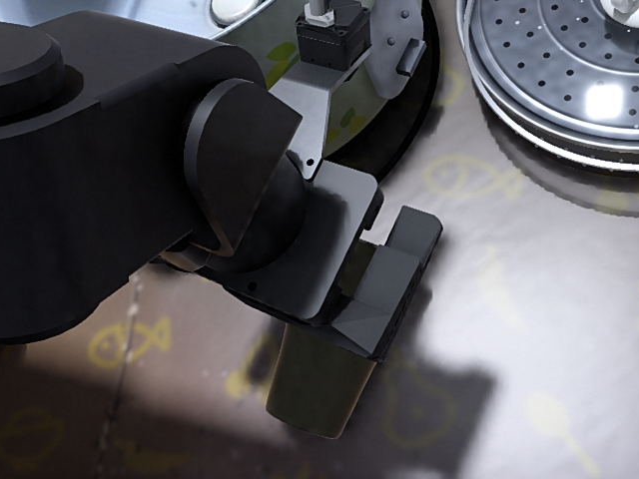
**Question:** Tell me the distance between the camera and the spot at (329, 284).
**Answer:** approximately 28.5 centimetres

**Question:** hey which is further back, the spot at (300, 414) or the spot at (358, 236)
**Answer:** the spot at (300, 414)

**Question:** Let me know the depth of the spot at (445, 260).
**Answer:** approximately 48.8 centimetres

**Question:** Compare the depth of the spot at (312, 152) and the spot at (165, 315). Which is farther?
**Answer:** the spot at (165, 315)

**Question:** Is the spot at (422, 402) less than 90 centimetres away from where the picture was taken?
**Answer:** yes

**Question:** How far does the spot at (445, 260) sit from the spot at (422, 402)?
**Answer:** approximately 9.5 centimetres

